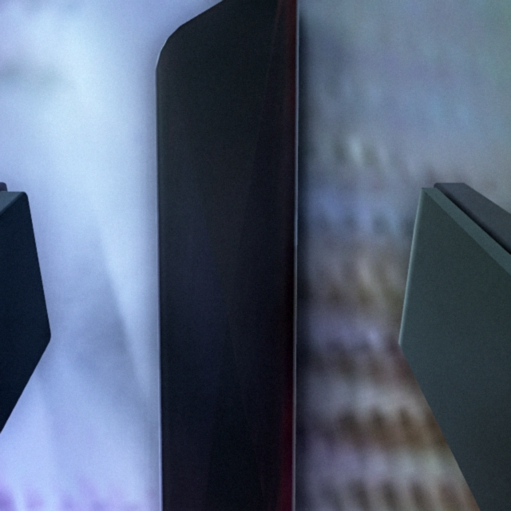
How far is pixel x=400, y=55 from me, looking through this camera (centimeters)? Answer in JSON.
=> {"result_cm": 9.4}
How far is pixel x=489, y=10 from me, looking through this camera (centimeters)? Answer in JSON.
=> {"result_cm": 9.6}
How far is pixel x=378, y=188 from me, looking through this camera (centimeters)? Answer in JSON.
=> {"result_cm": 9.2}
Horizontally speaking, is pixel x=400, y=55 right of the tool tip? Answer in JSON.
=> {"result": true}
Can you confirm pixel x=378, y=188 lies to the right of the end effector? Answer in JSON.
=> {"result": true}
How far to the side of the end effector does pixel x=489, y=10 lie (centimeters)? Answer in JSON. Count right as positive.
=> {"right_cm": 4.7}
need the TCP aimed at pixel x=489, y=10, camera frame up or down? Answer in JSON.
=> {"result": "up"}
